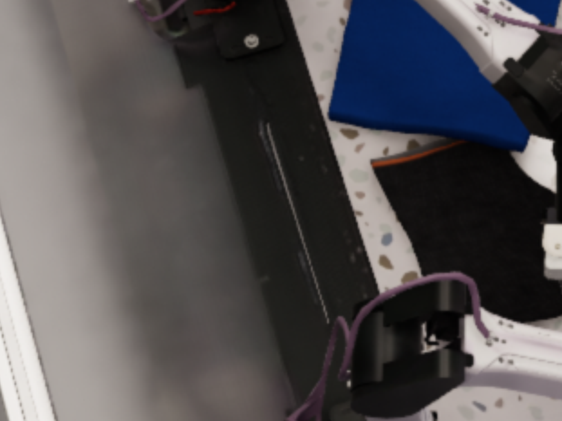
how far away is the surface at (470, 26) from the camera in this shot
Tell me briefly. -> Looks like 8.6 ft.
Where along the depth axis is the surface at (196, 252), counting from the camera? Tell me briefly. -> Roughly 9.6 ft.
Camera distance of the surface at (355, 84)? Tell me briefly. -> About 9.8 ft.
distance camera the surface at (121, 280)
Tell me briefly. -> Close to 9.6 ft.
